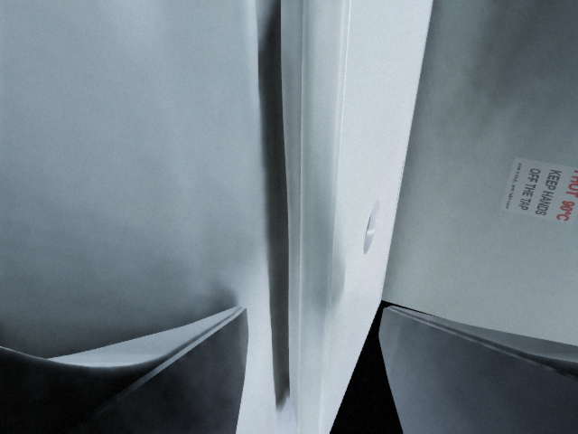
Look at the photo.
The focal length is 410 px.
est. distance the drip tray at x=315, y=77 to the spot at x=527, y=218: 14.3 cm.
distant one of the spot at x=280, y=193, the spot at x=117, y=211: The spot at x=280, y=193.
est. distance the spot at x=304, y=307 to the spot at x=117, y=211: 6.6 cm.
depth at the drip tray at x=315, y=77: 7.7 cm.
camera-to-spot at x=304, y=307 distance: 11.4 cm.
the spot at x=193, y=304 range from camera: 9.0 cm.
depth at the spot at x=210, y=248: 9.1 cm.
